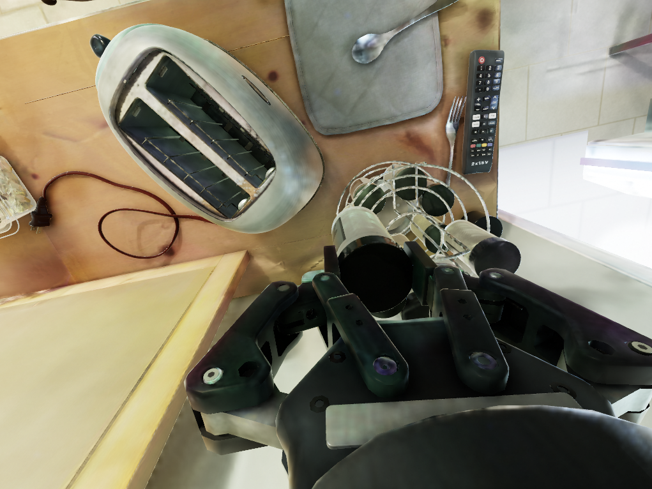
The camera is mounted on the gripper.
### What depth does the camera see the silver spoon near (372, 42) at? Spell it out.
forty centimetres

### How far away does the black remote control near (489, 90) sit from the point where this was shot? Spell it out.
forty-one centimetres

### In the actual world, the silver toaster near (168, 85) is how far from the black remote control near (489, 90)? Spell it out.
forty-three centimetres

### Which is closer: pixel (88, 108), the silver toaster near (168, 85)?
the silver toaster near (168, 85)

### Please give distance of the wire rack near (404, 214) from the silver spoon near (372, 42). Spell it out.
twenty-seven centimetres

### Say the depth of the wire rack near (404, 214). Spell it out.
thirty-two centimetres

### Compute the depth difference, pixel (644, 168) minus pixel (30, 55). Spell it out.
sixty-four centimetres

